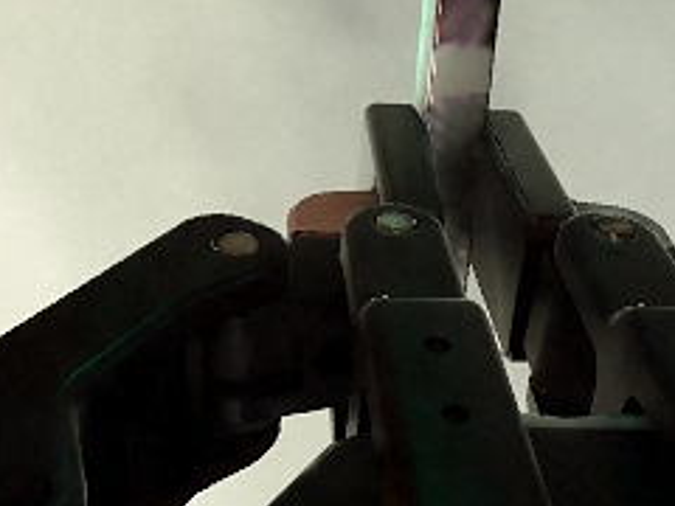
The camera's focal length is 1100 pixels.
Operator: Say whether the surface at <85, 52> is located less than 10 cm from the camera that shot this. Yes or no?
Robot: no
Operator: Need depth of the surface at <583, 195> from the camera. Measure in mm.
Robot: 271 mm
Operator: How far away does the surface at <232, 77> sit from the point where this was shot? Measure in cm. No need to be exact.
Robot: 25 cm
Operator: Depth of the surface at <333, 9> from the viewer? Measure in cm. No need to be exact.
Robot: 25 cm
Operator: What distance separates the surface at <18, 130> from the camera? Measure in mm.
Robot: 253 mm
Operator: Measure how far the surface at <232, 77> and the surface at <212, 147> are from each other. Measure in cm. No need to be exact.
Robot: 2 cm
